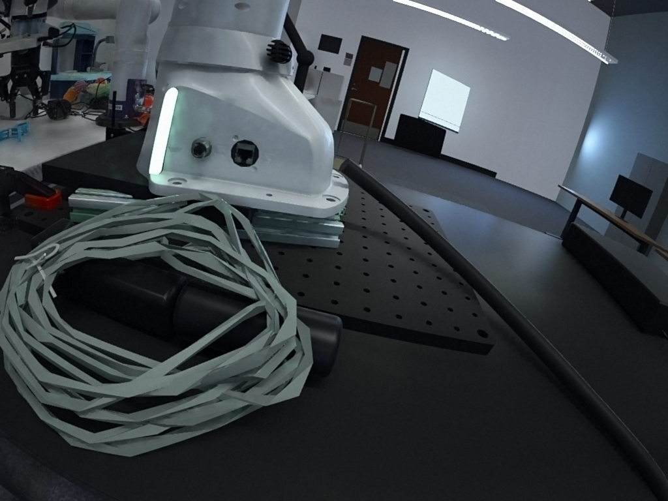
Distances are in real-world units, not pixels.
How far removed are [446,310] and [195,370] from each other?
0.695 ft

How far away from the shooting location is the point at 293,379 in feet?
0.488

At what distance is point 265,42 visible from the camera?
25.0 cm

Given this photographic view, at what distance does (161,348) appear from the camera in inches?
7.19

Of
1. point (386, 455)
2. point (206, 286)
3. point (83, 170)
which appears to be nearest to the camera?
point (386, 455)

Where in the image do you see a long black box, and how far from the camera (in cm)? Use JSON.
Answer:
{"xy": [630, 278], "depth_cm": 40.2}

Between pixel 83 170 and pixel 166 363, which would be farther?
pixel 83 170

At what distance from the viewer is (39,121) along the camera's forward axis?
0.633 metres

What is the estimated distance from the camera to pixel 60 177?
255 millimetres

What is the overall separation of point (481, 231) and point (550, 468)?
0.428 meters

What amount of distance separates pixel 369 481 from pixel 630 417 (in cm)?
26.9

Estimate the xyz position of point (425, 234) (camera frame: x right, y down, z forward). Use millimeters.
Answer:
(92, -16, 332)

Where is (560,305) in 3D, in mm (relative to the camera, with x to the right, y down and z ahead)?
(291, 71, 366)

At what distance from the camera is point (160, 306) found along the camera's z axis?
0.173m

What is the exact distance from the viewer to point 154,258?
21.7cm

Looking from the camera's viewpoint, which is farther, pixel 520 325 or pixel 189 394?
pixel 520 325

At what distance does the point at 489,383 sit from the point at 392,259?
0.504 ft

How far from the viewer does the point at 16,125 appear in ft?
1.603
